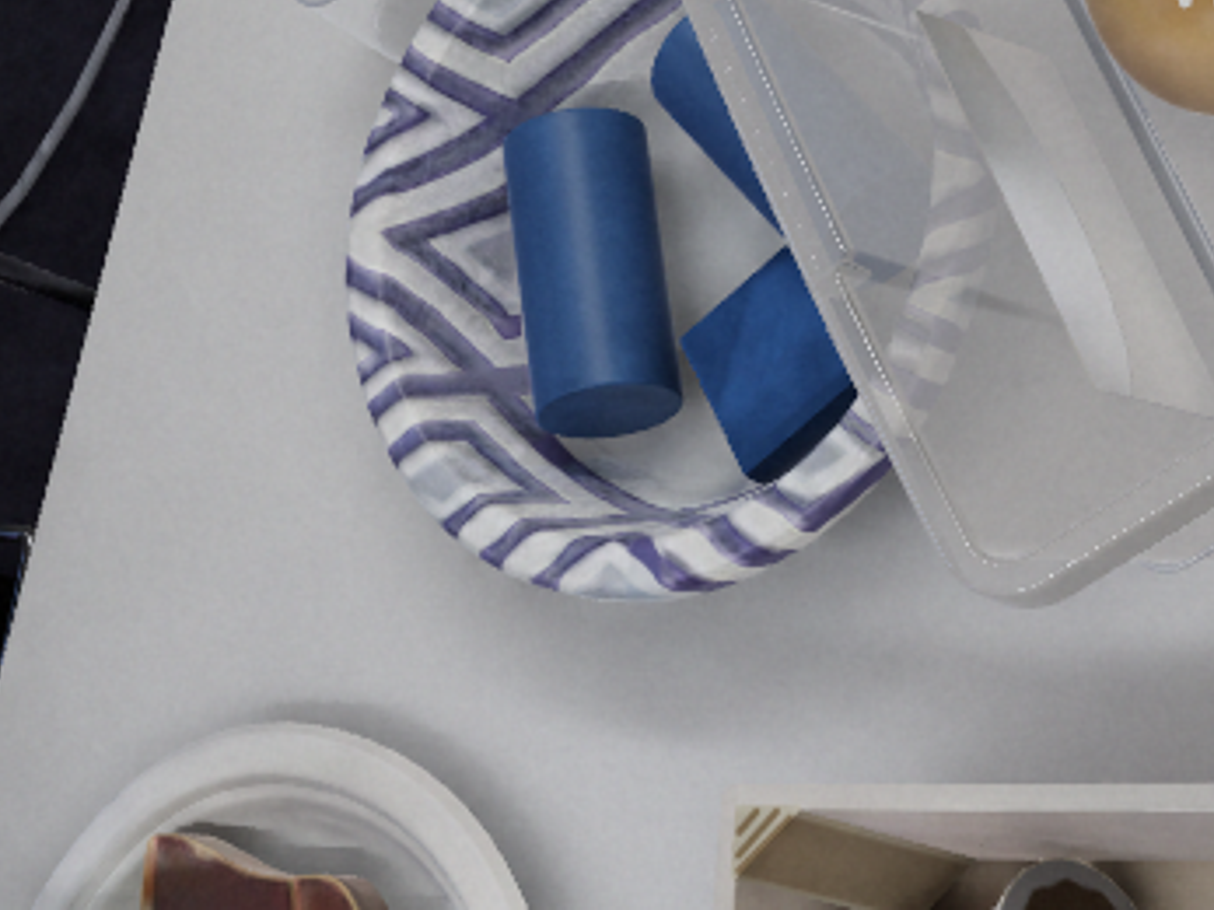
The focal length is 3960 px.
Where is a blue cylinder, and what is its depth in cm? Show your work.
Position in the image: (613, 327)
Opposite edges: (568, 109), (613, 436)
Size in pixels = √((613 − 568)² + (436 − 109)²) = 330 px
Physical size ≈ 6.6 cm
Distance = focal length × physical size / size in pixels = 3960 × 6.6 / 330 = 79.2 cm
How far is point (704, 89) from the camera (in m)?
0.768
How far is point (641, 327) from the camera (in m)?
0.772
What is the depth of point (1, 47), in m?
2.082
